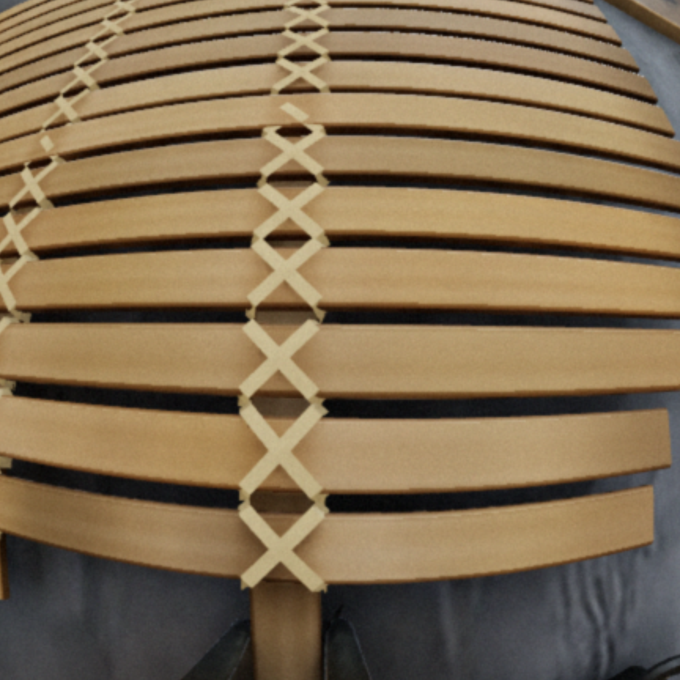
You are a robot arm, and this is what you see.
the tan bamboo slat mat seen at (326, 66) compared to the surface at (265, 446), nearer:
the surface at (265, 446)
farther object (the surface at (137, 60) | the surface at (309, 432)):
the surface at (137, 60)
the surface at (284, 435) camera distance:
7.8 cm
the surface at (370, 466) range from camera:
7.7 cm
